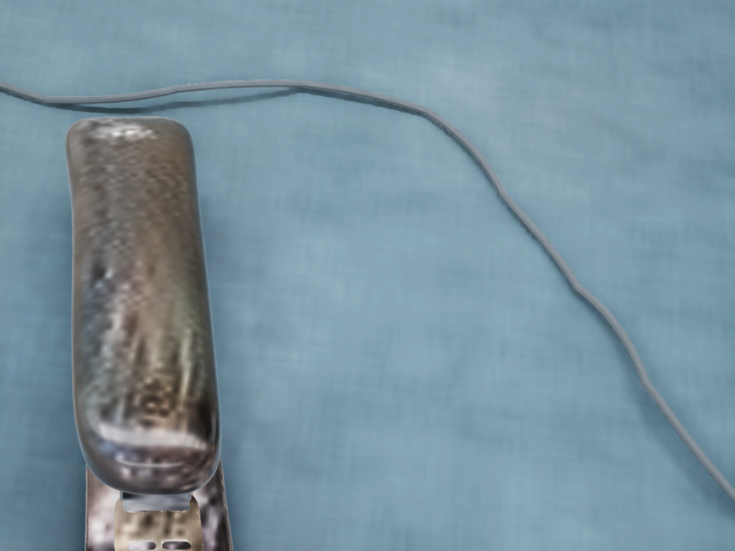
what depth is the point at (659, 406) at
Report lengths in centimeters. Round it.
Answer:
44 cm
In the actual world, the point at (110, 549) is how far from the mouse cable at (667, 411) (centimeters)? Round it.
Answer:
14 cm
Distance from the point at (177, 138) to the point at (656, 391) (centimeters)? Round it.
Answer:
13 cm
